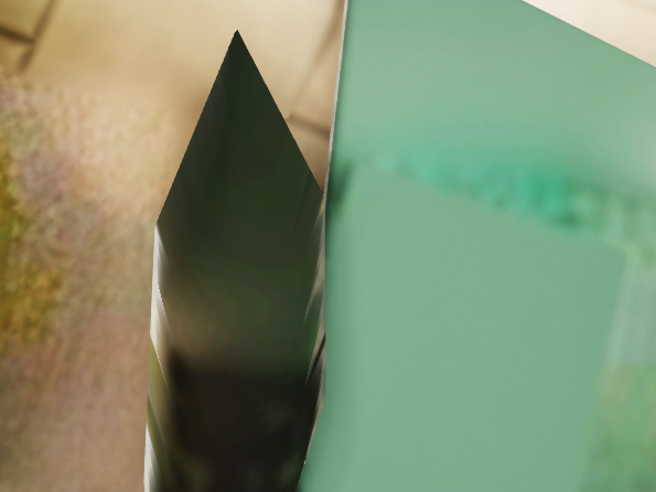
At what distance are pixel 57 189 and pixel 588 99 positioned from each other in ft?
0.687

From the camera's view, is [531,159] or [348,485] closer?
[348,485]

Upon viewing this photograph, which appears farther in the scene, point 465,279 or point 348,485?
point 465,279

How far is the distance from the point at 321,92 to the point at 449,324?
11.5cm

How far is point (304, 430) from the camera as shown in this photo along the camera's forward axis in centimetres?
27.2

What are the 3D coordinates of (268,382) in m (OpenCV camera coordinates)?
(-0.018, 0.041, 0.272)

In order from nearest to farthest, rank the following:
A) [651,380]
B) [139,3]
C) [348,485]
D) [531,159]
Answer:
[348,485] < [651,380] < [531,159] < [139,3]

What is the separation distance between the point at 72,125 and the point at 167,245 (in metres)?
0.088

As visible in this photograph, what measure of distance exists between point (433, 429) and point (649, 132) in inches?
5.81

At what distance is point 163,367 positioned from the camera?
278mm

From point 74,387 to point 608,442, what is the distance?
0.191 m

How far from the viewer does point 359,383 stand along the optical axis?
308mm

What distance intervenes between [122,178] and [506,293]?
0.503 ft

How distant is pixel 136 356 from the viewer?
12.94 inches

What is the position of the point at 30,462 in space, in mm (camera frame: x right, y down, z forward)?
(-104, 76, 313)

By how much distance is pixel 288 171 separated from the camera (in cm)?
30.6

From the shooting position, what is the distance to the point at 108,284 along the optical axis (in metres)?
0.336

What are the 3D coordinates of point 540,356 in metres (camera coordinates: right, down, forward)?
(0.076, 0.040, 0.318)

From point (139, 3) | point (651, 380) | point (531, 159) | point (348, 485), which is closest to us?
point (348, 485)

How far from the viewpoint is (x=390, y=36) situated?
13.81 inches

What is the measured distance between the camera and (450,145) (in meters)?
0.339

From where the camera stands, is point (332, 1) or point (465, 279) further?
point (332, 1)

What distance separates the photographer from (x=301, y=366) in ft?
0.912
